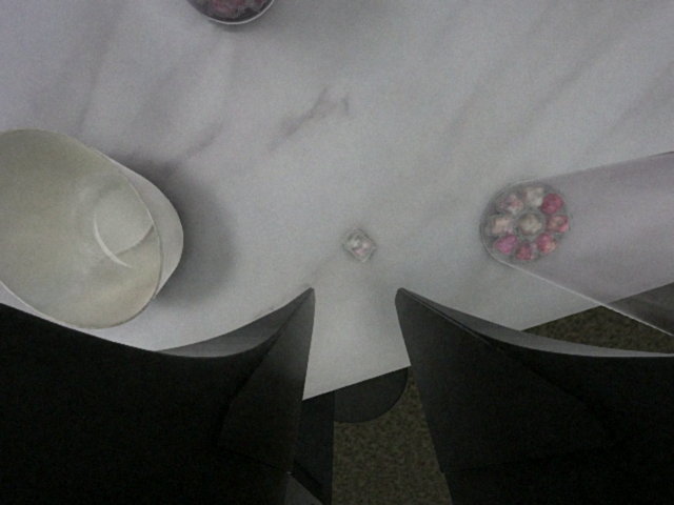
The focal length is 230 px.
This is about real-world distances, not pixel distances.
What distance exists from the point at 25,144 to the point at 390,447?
1.602 m

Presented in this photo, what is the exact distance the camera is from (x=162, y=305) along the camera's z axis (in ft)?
0.656

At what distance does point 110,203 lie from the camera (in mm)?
181

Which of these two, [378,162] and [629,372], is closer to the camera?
[629,372]

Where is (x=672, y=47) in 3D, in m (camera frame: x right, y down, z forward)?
(0.227, -0.139, 0.155)

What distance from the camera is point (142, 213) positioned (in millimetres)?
182

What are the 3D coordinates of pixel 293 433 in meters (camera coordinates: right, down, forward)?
(-0.015, 0.061, 0.077)

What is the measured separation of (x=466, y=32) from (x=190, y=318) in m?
0.304

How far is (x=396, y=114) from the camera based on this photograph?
166 millimetres

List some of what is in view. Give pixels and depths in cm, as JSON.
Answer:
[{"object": "candy", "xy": [358, 238], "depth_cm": 17.6}, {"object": "small white bowl", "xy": [62, 246], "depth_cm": 17.2}]

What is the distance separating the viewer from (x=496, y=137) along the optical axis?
0.168m

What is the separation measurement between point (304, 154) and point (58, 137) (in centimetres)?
14.0

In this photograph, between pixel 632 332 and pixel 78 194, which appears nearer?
pixel 78 194

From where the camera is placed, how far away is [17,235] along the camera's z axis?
0.504 ft

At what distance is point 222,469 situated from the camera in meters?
0.033

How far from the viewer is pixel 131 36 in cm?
15.9

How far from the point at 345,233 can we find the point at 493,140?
0.128m
